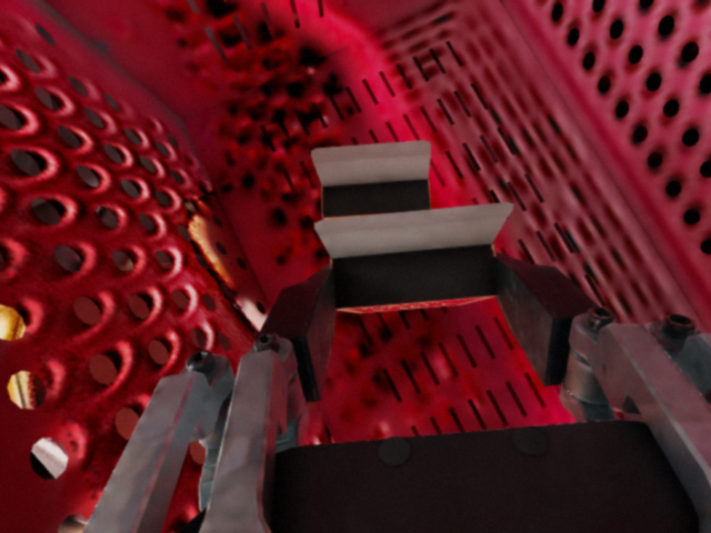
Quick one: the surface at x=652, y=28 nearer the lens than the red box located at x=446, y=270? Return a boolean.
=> False
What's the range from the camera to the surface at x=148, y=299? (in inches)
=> About 6.6 inches.
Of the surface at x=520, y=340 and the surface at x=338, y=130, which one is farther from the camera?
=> The surface at x=338, y=130.
